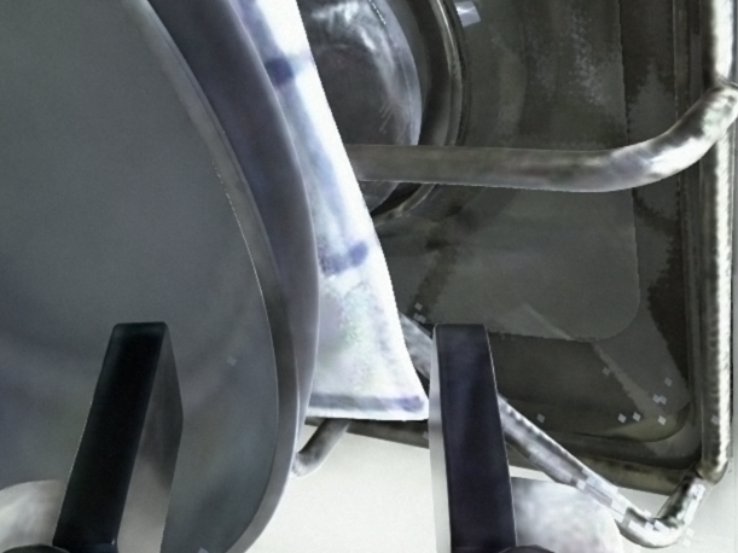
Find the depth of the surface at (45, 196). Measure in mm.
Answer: approximately 233 millimetres
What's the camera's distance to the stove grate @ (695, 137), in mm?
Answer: approximately 179 millimetres
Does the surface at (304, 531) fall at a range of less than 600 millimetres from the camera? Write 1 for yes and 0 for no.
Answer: 1
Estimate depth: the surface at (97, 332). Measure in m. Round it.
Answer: approximately 0.25 metres
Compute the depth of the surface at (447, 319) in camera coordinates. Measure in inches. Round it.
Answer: approximately 12 inches
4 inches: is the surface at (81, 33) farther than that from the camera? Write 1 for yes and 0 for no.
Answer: 1
